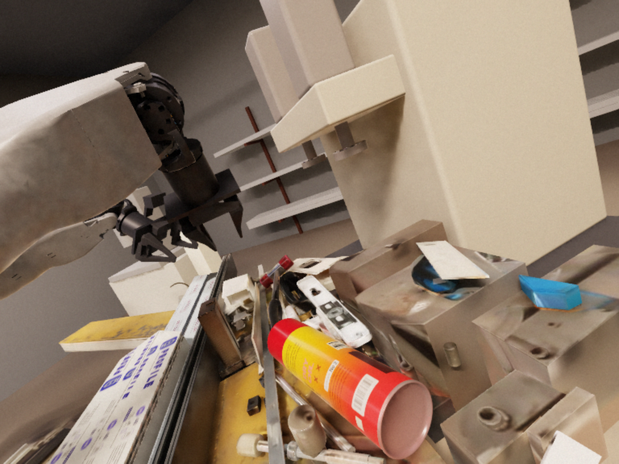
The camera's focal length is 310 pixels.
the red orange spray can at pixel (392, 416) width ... 65 mm.
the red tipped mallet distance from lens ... 748 mm.
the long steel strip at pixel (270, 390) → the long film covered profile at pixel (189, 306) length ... 510 mm.
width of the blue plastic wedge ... 25 mm.
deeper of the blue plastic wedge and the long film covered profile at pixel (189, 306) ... The long film covered profile.
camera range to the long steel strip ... 395 mm.
